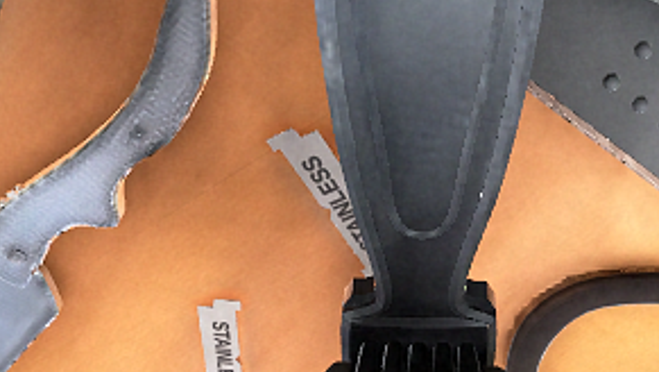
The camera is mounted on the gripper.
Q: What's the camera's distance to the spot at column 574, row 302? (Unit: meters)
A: From the viewpoint of this photo, the spot at column 574, row 302 is 0.168 m away.
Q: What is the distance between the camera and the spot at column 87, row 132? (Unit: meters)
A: In this image, the depth of the spot at column 87, row 132 is roughly 0.167 m.
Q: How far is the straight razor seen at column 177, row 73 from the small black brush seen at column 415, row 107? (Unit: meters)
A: distance from the straight razor seen at column 177, row 73 to the small black brush seen at column 415, row 107 is roughly 0.076 m
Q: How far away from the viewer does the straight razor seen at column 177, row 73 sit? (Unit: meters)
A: In camera coordinates, the straight razor seen at column 177, row 73 has a depth of 0.149 m.
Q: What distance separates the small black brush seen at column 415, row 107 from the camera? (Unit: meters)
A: From the lens, the small black brush seen at column 415, row 107 is about 0.084 m away.
